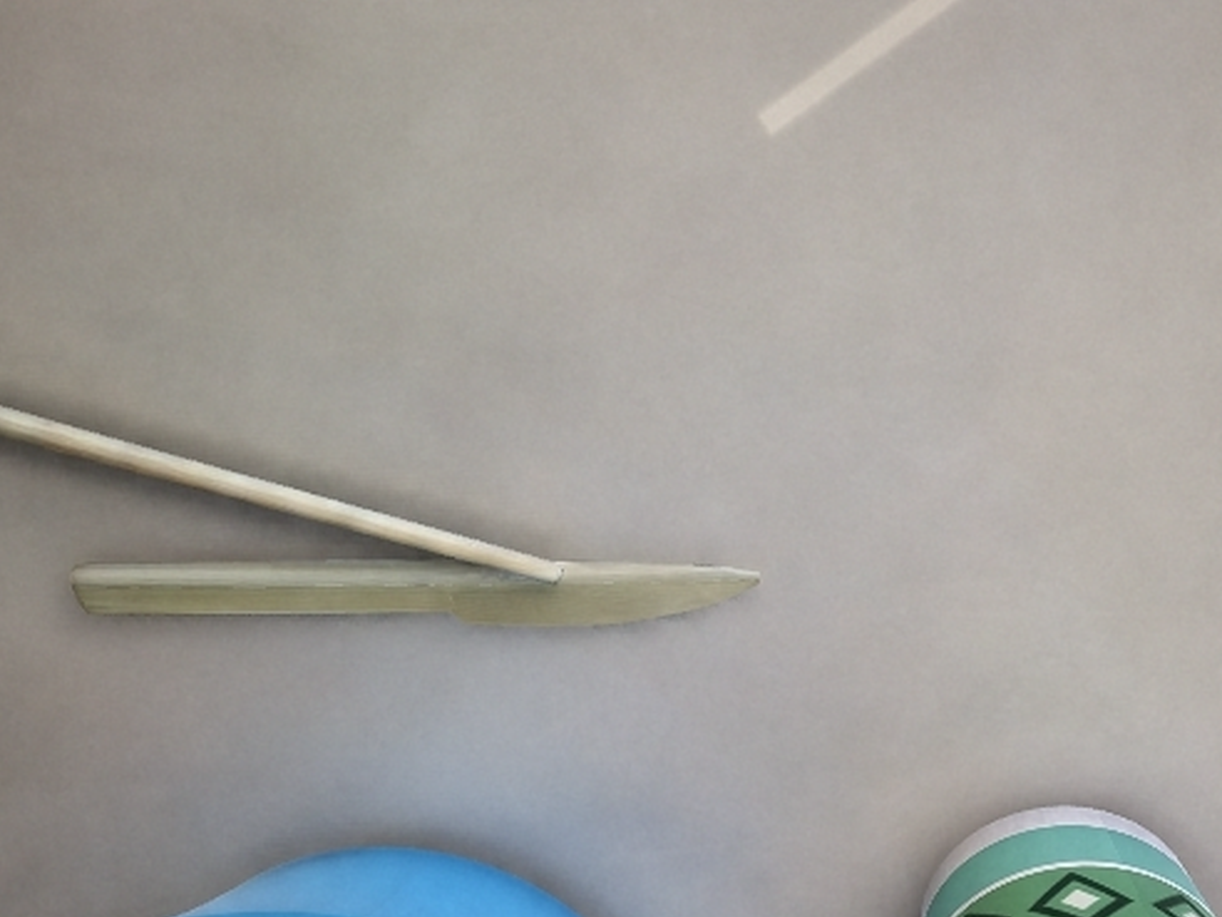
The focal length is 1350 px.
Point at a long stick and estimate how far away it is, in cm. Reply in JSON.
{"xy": [172, 468], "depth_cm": 27.3}
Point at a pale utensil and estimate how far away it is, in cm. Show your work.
Position in the image: (152, 585)
Opposite edges: (75, 592), (740, 592)
Span in pixels = 740 - 75 = 665 px
Actual span ≈ 14.2 cm
Distance from the camera = focal length * actual span / span in pixels = 1350 * 14.2 / 665 = 28.8 cm
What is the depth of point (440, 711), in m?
0.30
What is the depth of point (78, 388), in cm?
27.5
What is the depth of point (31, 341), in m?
0.27
